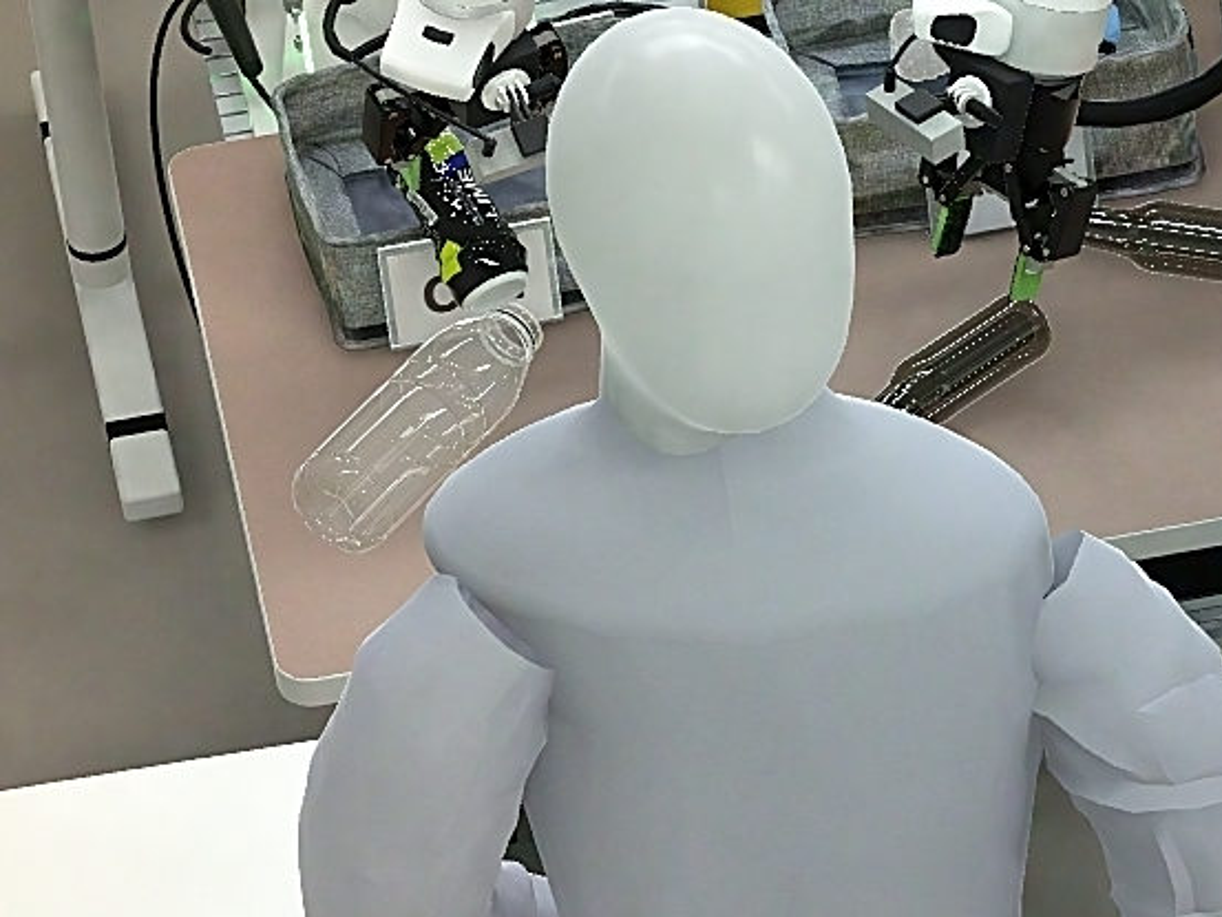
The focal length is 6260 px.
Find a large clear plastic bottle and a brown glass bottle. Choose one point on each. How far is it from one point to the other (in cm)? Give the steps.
Large clear plastic bottle: pixel (409, 458), depth ≈ 428.2 cm
Brown glass bottle: pixel (944, 361), depth ≈ 434.8 cm
Gap in the image plane ≈ 37.3 cm
Depth gap = 434.8 - 428.2 = 6.6 cm
Straight-line distance = √(gap in the image plane² + depth gap²) = √(37.3² + 6.6²) = 37.9 cm
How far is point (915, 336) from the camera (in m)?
4.450
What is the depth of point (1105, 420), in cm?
437.1
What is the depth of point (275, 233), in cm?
457.4
